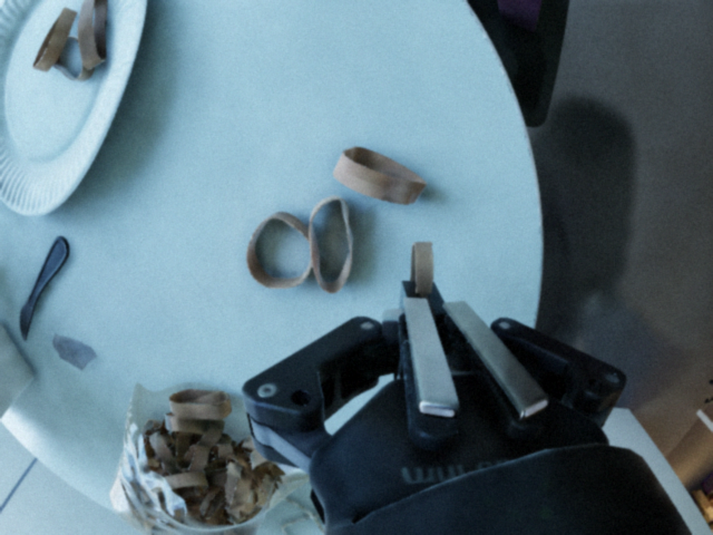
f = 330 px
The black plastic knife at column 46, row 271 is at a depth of twenty centimetres.
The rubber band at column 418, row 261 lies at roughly fifteen centimetres from the camera.
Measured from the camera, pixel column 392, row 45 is fifteen centimetres away.
